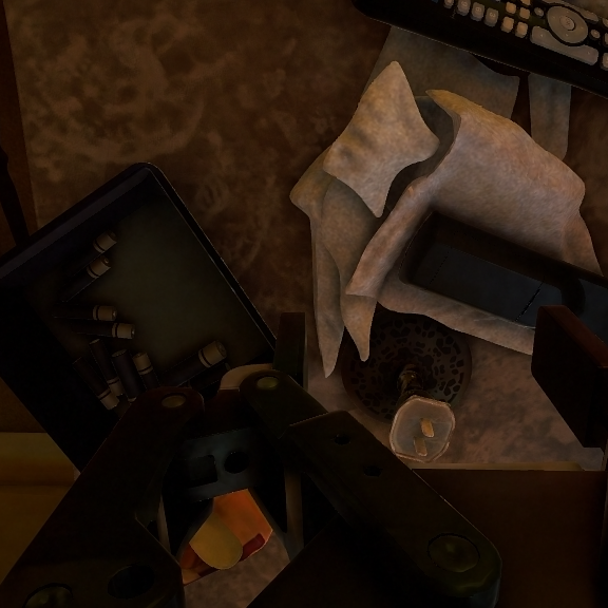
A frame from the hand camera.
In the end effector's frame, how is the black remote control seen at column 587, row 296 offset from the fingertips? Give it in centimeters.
Go 14.5 cm right, 6.5 cm down and 19.8 cm forward.
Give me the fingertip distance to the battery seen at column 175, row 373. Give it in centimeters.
The battery seen at column 175, row 373 is 28.6 cm away.
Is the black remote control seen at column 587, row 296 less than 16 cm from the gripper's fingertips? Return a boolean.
False
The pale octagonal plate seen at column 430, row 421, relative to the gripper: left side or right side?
That's right.
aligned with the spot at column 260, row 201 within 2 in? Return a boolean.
False
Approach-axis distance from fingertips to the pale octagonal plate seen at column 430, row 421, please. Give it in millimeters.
137 mm from the fingertips.
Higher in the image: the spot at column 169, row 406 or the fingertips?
In the image, the fingertips appear higher than the spot at column 169, row 406.
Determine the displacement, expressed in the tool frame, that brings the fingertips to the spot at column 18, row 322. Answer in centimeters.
Measured from the fingertips in the gripper's frame, the spot at column 18, row 322 lies 23.8 cm left, 9.6 cm down and 22.5 cm forward.
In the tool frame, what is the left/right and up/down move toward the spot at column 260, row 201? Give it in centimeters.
The alignment correction needed for the spot at column 260, row 201 in the gripper frame is 6.6 cm left and 1.3 cm down.
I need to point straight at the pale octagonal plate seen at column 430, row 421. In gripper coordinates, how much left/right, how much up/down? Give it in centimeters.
Go 3.7 cm right and 12.0 cm down.
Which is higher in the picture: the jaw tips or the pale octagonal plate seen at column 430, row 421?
In the picture, the jaw tips appear higher than the pale octagonal plate seen at column 430, row 421.
